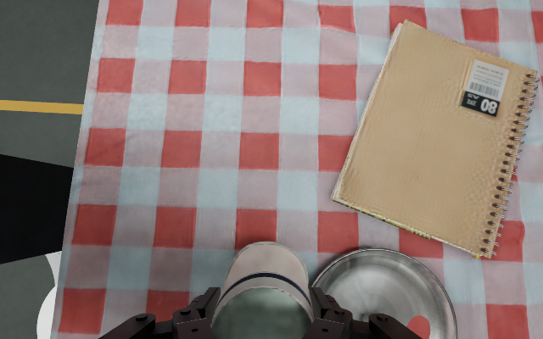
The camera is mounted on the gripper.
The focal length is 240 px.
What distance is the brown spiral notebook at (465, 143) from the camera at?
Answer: Around 245 millimetres
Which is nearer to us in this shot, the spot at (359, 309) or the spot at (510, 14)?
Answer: The spot at (359, 309)
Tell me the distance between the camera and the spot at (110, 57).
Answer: Around 272 millimetres
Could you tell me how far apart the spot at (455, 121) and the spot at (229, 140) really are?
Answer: Around 231 millimetres
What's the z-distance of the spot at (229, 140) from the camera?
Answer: Around 255 millimetres
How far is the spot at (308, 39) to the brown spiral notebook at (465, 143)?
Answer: Around 194 millimetres
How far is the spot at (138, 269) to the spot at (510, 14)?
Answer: Around 486 millimetres
